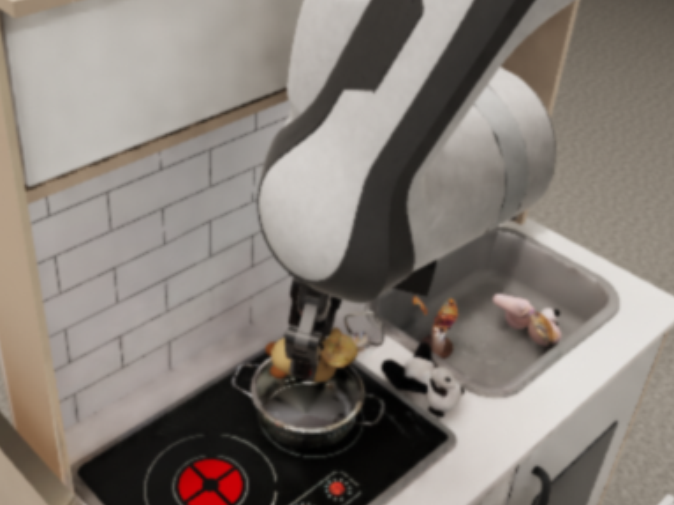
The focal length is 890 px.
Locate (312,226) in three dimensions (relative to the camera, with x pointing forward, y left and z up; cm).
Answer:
(43.7, 1.2, 1.3)

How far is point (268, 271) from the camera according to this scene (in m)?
0.867

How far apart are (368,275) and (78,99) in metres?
0.218

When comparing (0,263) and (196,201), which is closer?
(0,263)

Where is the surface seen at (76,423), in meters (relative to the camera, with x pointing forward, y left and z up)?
(0.768, 0.227, -0.148)

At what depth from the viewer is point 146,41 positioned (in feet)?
1.785

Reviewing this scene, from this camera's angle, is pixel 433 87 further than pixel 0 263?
No

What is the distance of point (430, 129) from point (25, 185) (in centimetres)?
27.8

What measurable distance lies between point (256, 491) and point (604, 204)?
1.828 meters

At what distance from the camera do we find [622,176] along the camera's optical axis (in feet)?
8.115

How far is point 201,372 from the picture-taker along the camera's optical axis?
828 millimetres

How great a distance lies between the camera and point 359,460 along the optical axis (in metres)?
0.757

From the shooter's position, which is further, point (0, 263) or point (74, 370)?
point (74, 370)

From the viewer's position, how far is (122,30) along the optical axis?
0.527m

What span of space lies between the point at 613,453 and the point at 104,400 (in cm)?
61.1

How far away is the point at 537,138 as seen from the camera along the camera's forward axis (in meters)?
0.494

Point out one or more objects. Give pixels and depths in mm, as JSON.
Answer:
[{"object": "yellow toy", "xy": [344, 349], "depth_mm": 729}, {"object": "silver metal pot", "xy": [282, 403], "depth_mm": 798}]

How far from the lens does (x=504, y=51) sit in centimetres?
36.7
